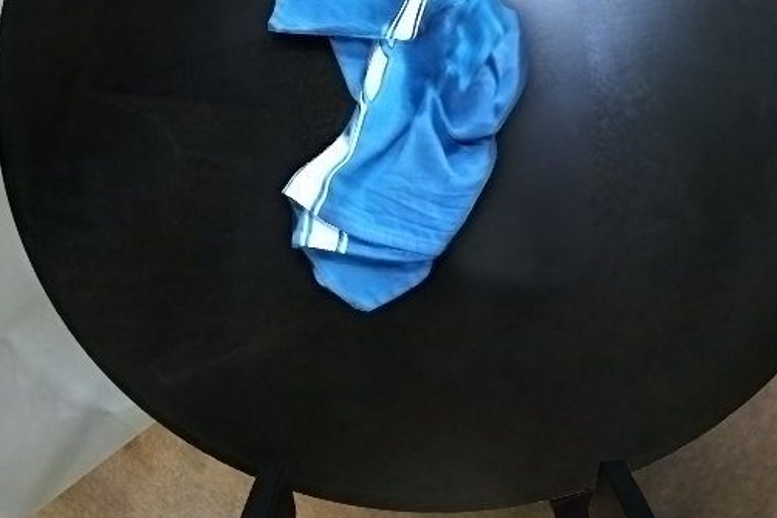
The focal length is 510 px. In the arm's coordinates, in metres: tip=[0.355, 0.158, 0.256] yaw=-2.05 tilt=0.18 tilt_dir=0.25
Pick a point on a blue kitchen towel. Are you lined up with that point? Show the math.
Blue kitchen towel: pixel (426, 30)
Spot straight below the gripper: (472, 284)
Offset right in the picture ≈ -0.035 m
Offset up in the picture ≈ 0.205 m
Picture right, in the arm's axes = (cos(yaw), sin(yaw)) = (cos(-2.05), sin(-2.05)) = (-0.461, -0.887)
Picture up, in the arm's axes = (-sin(yaw), cos(yaw)) = (0.887, -0.461)
Move = offset right × picture right + offset up × picture up = -0.035 × (-0.461, -0.887) + 0.205 × (0.887, -0.461) = (0.198, -0.063) m
Goal = tip + move = (0.355, 0.158) + (0.198, -0.063) = (0.553, 0.095) m
Length of the move = √(0.198² + (-0.063)²) = 0.208 m
Lined up (within 0.02 m)? 0.208 ≥ 0.02, so no
